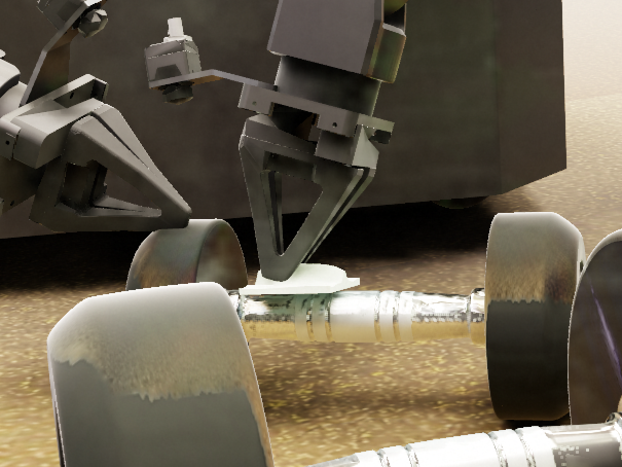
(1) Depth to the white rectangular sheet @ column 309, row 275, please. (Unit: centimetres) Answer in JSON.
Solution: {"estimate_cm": 86.5}
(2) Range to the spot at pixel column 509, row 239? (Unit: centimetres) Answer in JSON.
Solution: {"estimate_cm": 80.8}
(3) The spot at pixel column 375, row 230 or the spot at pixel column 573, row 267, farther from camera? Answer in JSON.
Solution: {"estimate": "spot at pixel column 375, row 230"}
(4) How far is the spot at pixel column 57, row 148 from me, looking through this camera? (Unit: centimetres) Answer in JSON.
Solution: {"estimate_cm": 84.7}
